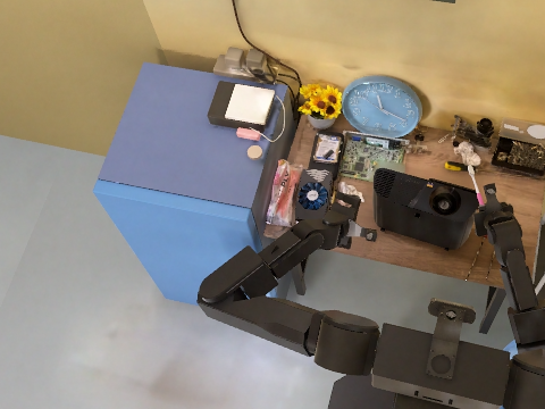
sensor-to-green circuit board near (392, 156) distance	2.43 m
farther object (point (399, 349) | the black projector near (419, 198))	the black projector near (419, 198)
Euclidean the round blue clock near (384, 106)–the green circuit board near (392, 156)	0.17 m
